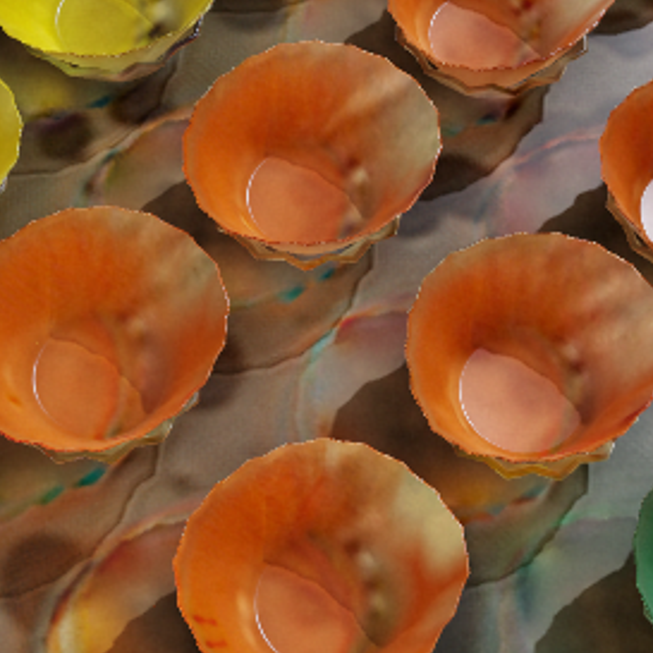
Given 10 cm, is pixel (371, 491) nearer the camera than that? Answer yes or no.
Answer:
No
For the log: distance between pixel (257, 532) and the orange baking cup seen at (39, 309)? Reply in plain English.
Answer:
About 5.4 cm, straight-line.
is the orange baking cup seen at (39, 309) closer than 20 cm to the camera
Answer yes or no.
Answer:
No
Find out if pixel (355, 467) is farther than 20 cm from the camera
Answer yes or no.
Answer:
Yes
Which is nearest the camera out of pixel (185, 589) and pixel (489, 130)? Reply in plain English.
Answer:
It's pixel (185, 589).
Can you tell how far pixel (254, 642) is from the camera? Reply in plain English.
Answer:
It's about 27.4 cm away.
